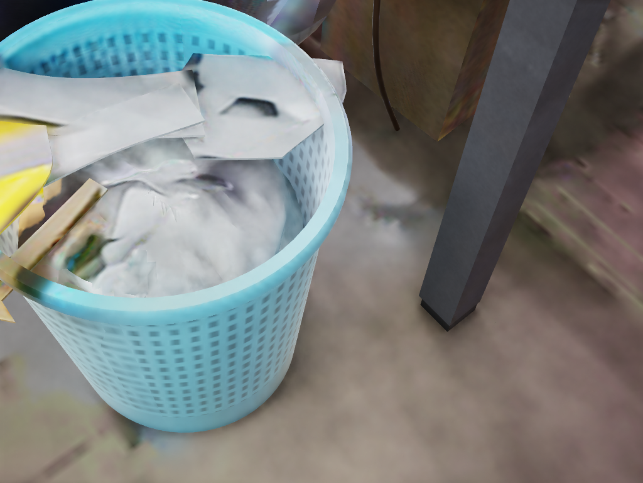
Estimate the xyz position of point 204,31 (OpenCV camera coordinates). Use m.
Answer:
(-0.091, -0.162, 0.681)

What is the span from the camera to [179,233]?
618mm

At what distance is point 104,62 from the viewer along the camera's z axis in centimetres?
69.5

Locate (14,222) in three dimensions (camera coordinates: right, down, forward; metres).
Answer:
(-0.236, -0.015, 0.677)

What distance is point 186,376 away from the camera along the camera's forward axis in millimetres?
647

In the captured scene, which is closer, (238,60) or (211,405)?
(238,60)

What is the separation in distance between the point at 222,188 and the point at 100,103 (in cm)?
10.7

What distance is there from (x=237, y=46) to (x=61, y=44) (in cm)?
13.2

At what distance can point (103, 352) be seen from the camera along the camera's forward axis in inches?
24.16

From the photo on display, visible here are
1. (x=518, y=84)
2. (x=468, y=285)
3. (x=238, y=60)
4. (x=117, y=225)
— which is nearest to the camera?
(x=518, y=84)

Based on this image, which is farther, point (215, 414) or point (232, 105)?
point (215, 414)

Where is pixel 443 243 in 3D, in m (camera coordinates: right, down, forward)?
(0.105, 0.001, 0.756)

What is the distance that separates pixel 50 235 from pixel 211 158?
0.124 meters

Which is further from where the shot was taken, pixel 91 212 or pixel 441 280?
pixel 441 280

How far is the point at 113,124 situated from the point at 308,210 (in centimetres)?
17.7

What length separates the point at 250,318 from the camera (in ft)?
1.963

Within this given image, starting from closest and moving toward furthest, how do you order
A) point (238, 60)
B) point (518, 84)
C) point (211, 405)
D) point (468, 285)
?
point (518, 84)
point (238, 60)
point (211, 405)
point (468, 285)

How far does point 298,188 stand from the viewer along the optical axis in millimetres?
729

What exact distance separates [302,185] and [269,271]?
185 mm

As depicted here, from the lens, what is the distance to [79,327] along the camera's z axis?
58.1 cm

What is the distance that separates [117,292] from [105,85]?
0.504ft

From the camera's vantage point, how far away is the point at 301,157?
701mm

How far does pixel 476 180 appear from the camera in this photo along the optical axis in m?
0.666
